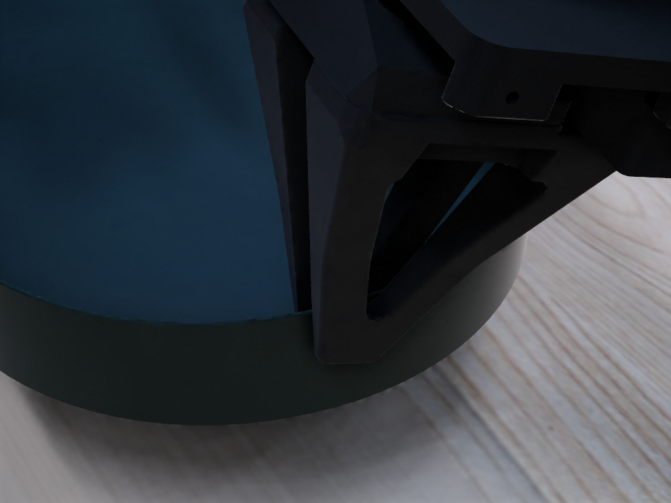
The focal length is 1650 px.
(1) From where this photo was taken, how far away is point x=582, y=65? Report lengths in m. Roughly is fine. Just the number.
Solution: 0.27
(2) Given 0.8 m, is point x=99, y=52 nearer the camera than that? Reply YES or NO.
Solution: YES
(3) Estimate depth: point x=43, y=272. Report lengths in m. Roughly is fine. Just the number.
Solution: 0.40
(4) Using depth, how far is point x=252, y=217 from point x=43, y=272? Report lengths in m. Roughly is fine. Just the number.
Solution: 0.05
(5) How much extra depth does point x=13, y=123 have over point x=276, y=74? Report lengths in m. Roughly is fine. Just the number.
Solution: 0.13
